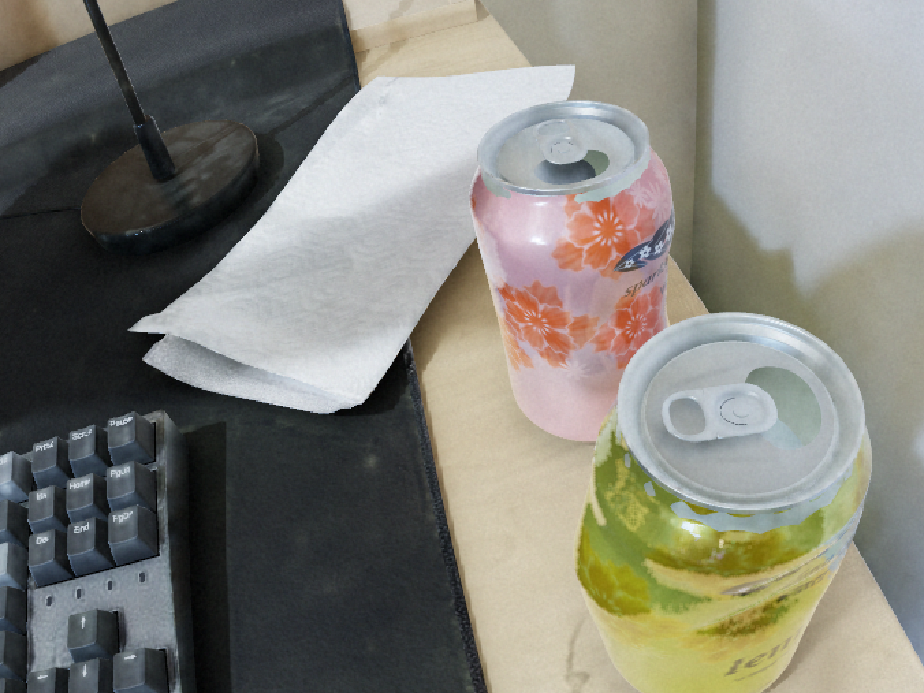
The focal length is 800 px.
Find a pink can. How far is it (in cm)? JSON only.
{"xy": [589, 263], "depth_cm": 23.6}
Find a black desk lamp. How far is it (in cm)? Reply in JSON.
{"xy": [220, 172], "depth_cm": 44.6}
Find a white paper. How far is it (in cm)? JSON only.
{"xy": [390, 157], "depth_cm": 46.2}
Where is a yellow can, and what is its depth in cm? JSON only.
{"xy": [737, 397], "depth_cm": 17.1}
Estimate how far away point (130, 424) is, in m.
0.30
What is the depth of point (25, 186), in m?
0.53
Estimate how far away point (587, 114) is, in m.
0.26
